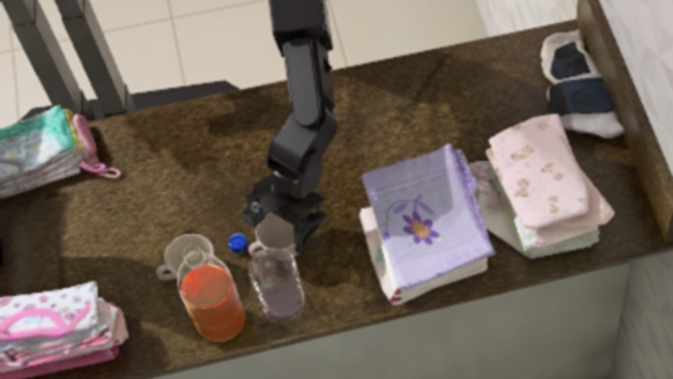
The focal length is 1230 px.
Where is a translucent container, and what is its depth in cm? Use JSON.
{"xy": [272, 285], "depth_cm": 204.2}
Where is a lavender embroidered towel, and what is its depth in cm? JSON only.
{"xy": [403, 200], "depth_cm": 203.1}
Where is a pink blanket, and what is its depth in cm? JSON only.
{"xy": [525, 156], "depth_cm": 206.4}
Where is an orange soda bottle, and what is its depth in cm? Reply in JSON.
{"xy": [200, 283], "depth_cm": 185.8}
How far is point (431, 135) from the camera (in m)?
2.230
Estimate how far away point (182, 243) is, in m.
2.058
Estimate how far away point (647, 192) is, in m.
2.161
